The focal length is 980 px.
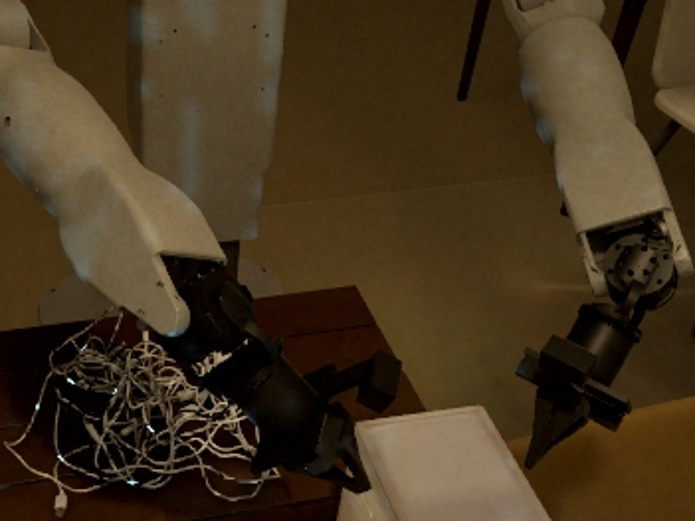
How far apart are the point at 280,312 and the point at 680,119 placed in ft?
5.08

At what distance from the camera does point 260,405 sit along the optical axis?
2.613 feet

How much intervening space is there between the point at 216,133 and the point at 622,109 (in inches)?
19.89

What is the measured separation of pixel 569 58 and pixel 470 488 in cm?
49.1

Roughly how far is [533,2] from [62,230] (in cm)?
66.8

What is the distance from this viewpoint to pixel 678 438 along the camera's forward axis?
1690 mm

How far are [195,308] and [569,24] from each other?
0.62 meters

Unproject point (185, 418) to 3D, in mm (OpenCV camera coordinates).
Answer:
(-187, 183, 1113)

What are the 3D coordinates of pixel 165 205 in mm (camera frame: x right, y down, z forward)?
(-154, -47, 816)

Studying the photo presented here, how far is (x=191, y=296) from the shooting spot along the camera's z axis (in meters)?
0.76

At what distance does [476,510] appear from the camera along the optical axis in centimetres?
88.9

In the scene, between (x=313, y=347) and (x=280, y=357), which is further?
(x=313, y=347)

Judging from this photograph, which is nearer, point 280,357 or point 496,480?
point 280,357

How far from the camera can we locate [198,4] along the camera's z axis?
1.18 meters

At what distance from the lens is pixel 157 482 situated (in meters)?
1.04

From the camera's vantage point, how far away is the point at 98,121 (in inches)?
33.99

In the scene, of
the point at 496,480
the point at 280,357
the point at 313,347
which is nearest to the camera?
the point at 280,357

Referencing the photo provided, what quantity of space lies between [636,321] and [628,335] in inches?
2.18

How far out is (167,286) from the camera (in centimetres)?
75.5

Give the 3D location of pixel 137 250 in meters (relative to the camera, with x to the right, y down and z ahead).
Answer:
(-0.169, -0.008, 0.772)

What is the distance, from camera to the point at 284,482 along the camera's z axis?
1072 millimetres

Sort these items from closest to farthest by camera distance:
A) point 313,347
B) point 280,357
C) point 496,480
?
1. point 280,357
2. point 496,480
3. point 313,347
